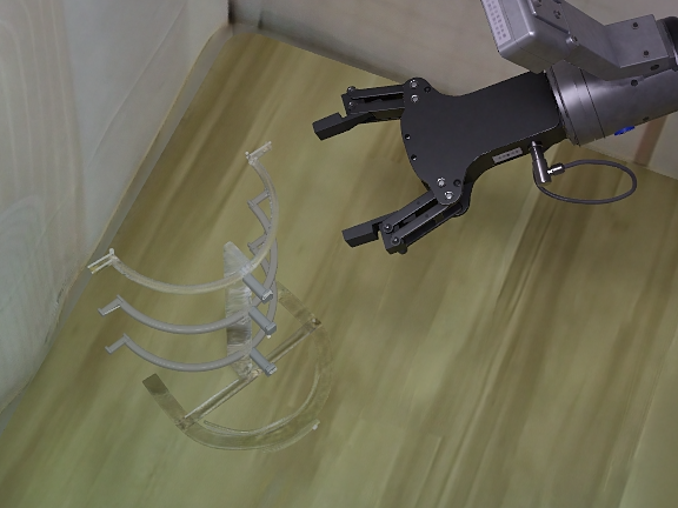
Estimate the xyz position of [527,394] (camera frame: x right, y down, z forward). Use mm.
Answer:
(146, 108, 1182)

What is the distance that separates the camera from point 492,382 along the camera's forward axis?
1.19 meters

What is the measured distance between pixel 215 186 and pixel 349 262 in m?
0.13

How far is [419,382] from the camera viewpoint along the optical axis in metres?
1.18

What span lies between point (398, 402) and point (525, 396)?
9.8 cm

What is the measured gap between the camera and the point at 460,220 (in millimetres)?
1261

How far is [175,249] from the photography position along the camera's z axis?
1.24m

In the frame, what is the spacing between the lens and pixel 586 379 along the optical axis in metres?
1.19

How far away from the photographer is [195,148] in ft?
4.22

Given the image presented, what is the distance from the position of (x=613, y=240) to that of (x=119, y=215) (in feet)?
1.35

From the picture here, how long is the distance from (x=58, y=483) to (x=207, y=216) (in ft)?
0.84

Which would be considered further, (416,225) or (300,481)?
(300,481)

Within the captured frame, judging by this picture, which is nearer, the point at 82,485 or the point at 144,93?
the point at 82,485

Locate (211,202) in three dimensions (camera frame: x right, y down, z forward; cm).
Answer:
(-10.5, -4.2, 126.0)

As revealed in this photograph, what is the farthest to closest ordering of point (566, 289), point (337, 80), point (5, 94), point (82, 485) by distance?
point (337, 80) → point (566, 289) → point (82, 485) → point (5, 94)

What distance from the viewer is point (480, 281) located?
1.23 m

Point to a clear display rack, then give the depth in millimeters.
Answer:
(244, 286), 1045 millimeters

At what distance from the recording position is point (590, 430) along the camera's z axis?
3.834ft
